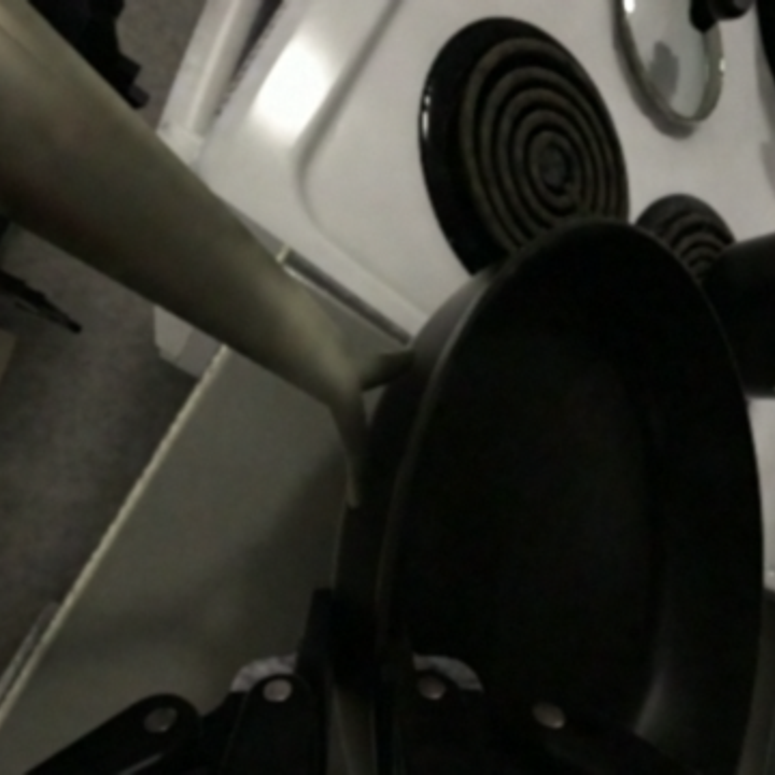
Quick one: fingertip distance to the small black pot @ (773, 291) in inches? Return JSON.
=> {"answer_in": 14.3}
